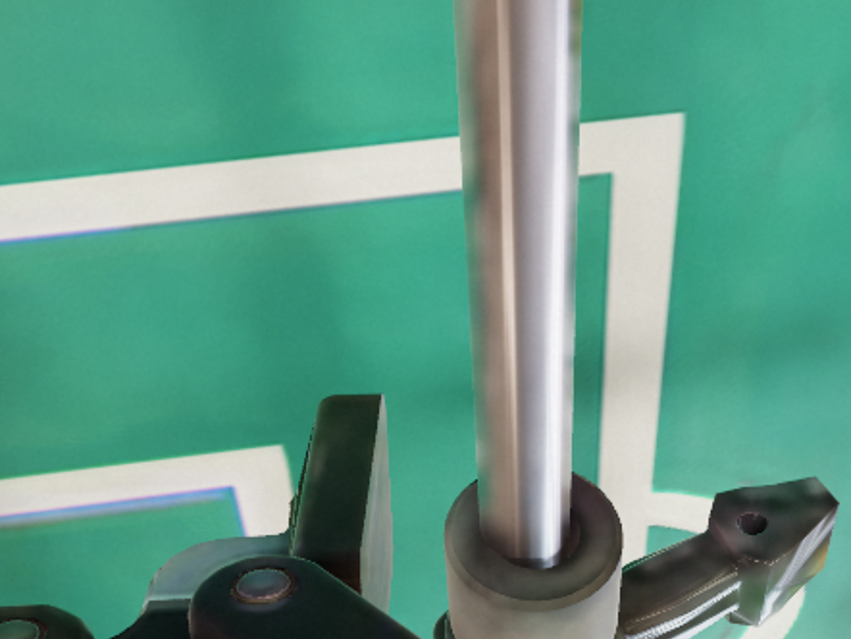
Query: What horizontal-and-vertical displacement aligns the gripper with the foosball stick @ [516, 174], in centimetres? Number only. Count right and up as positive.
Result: -2.6, 2.2
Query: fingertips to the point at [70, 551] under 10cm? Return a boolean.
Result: false
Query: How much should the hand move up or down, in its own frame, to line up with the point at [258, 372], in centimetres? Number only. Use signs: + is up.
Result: -5.9
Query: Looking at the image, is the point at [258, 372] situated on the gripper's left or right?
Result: left
